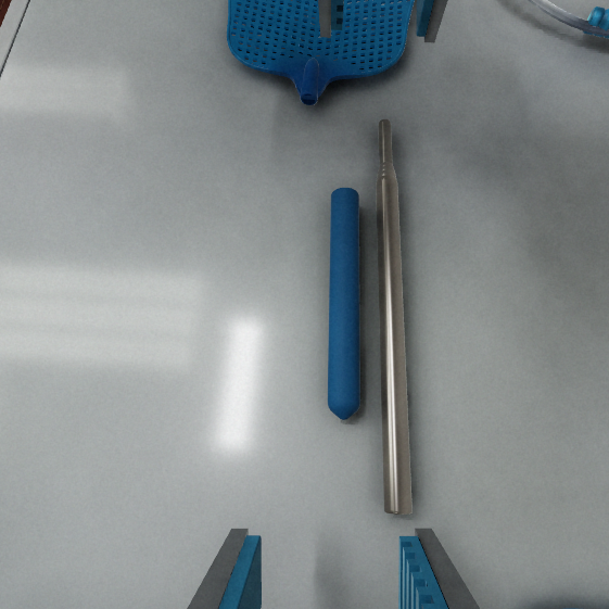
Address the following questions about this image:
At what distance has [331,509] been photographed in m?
0.139

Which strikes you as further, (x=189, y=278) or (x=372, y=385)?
(x=189, y=278)

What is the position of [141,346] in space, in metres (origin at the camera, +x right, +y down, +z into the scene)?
(-0.065, 0.018, 0.165)

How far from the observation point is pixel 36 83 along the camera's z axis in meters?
0.217

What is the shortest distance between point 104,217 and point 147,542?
0.136 meters

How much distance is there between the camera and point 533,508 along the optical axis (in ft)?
0.442

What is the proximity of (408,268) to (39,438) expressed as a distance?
0.160 m

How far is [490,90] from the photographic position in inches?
7.94

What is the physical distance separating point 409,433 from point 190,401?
0.085 m

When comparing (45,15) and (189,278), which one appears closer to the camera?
(189,278)

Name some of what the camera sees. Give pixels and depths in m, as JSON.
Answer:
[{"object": "blue handle grip", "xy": [343, 224], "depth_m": 0.165}, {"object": "silver metal telescoping rod", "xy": [402, 489], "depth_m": 0.131}]

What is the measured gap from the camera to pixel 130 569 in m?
0.136

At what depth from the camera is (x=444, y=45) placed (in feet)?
0.700

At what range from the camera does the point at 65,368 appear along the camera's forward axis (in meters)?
0.164

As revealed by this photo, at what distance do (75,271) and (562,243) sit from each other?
211mm

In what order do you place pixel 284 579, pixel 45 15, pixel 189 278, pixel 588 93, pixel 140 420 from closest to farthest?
1. pixel 284 579
2. pixel 140 420
3. pixel 189 278
4. pixel 588 93
5. pixel 45 15

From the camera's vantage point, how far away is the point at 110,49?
0.223 meters

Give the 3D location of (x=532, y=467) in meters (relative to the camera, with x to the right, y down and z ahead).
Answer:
(0.085, 0.061, 0.140)
